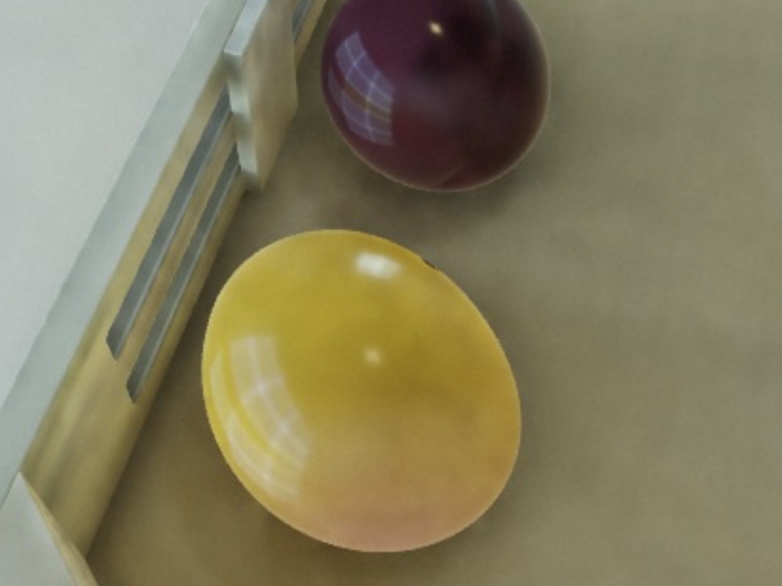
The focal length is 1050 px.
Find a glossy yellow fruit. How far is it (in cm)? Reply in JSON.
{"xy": [372, 351], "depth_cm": 17.7}
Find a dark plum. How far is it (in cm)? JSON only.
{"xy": [426, 29], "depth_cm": 22.3}
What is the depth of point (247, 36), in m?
0.227
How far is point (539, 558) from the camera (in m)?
0.214
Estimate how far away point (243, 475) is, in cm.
18.6
